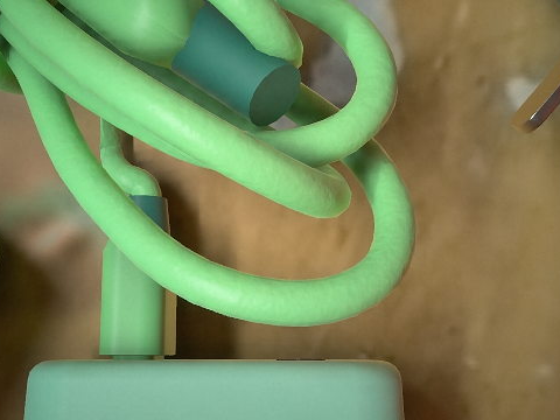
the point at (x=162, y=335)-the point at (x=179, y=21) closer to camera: The point at (x=179, y=21)
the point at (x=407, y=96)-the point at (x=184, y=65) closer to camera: The point at (x=184, y=65)
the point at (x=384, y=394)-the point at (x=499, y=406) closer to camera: The point at (x=384, y=394)
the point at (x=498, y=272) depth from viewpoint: 113 millimetres
